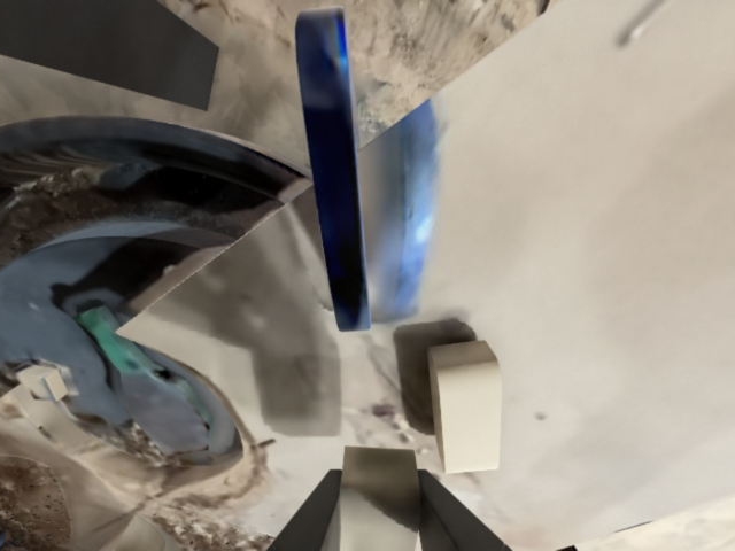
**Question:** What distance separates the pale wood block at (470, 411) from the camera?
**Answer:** From where the picture was taken, the pale wood block at (470, 411) is about 4.4 inches away.

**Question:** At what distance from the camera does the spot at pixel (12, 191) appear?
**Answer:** By my estimate, the spot at pixel (12, 191) is 4.9 inches from the camera.

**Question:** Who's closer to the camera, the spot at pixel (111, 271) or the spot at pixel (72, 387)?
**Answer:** Weighing the spot at pixel (111, 271) against the spot at pixel (72, 387) for camera distance, the nearer is the spot at pixel (111, 271).

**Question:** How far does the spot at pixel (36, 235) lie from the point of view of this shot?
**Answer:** Relative to the camera, the spot at pixel (36, 235) sits at a depth of 5.1 inches.

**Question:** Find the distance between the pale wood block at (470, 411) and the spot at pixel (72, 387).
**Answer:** The Euclidean distance from the pale wood block at (470, 411) to the spot at pixel (72, 387) measures 7.9 inches.

